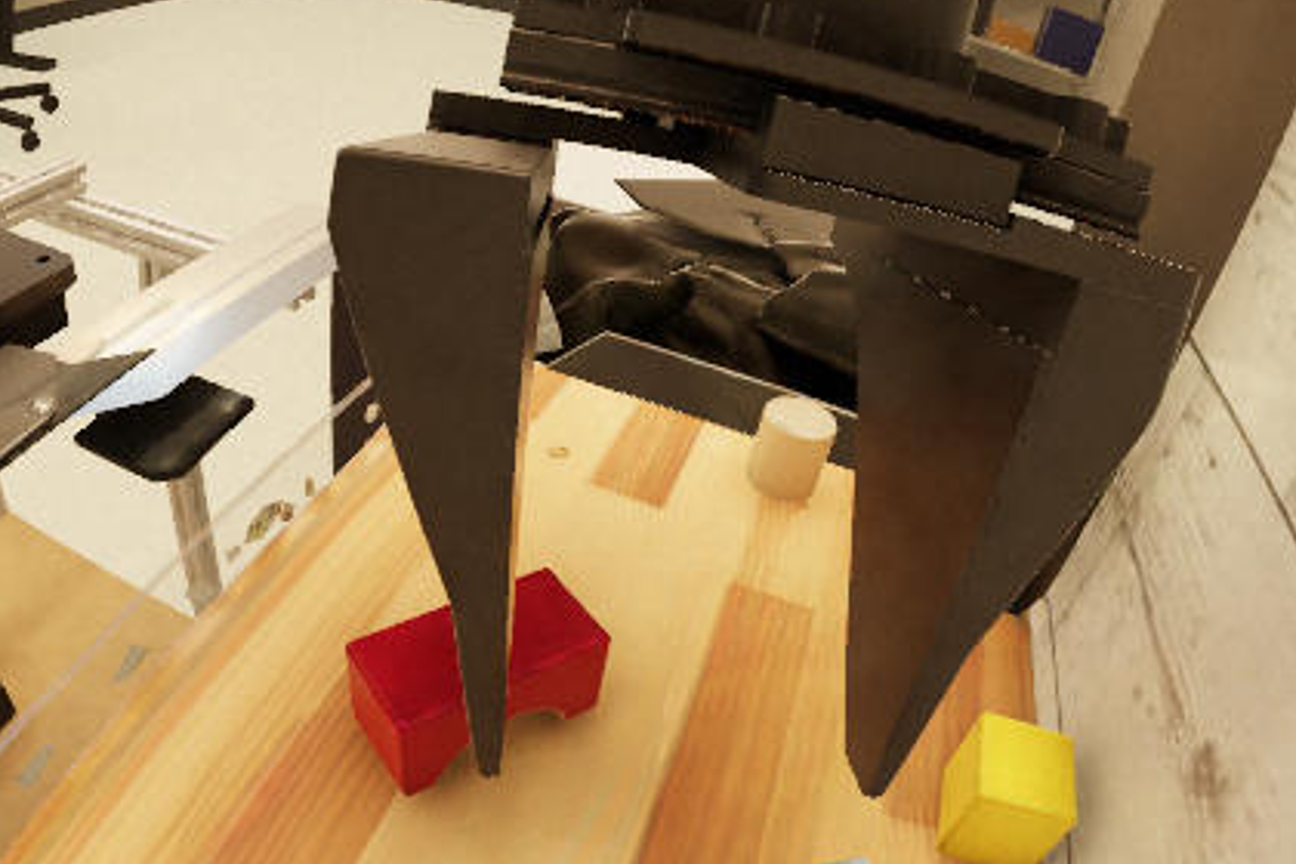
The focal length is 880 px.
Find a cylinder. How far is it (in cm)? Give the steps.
Pixel: (779, 436)
Opposite edges: (773, 499), (806, 401)
Size in pixels = √((806 − 773)² + (499 − 401)²) = 103 px
Physical size ≈ 3.9 cm
Depth = focal length × physical size / size in pixels = 880 × 3.9 / 103 = 33.3 cm
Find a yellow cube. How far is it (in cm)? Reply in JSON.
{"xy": [1007, 800], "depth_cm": 20.0}
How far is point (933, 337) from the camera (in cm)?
13.1
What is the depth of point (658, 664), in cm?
24.8
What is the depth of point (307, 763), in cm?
18.7
